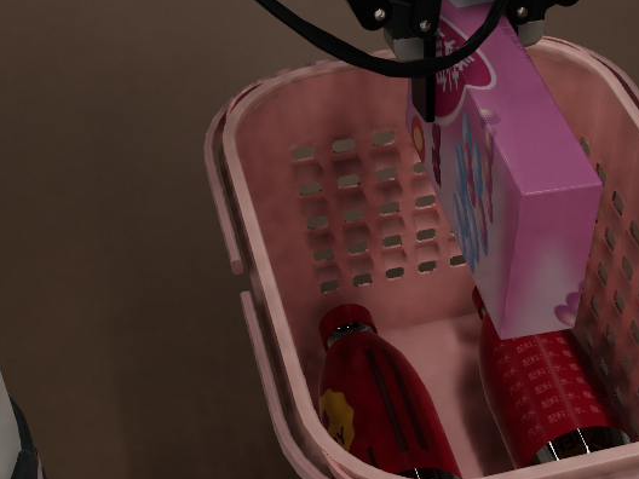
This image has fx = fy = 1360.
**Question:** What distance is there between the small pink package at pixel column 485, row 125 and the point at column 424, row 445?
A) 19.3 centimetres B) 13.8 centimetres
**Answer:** A)

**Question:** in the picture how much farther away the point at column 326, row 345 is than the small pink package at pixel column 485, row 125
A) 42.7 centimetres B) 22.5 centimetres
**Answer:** B)

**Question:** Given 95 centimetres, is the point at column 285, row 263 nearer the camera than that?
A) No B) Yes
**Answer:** B)

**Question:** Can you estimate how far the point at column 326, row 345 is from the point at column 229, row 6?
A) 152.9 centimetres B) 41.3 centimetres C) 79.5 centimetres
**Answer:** B)

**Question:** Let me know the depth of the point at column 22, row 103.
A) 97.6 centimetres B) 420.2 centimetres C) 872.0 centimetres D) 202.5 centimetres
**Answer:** A)

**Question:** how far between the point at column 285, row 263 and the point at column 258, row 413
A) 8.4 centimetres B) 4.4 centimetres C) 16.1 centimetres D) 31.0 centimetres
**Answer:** A)

